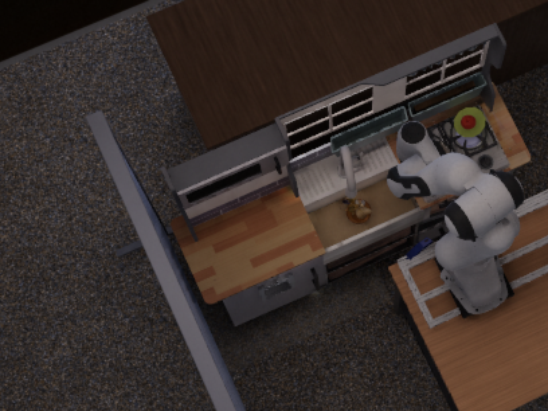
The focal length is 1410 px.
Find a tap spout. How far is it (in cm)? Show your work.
Location: (347, 164)
Edges: (343, 146), (352, 198)
Size in pixels = √((352 − 343)² + (198 − 146)²) = 53 px
Actual size ≈ 16.0 cm
Depth = focal length × actual size ÷ size in pixels = 1410 × 16.0 ÷ 53 = 425.7 cm
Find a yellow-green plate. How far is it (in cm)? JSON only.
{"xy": [464, 112], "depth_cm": 436.6}
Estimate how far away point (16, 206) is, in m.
4.817
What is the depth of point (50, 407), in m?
4.671
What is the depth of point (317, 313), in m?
4.781
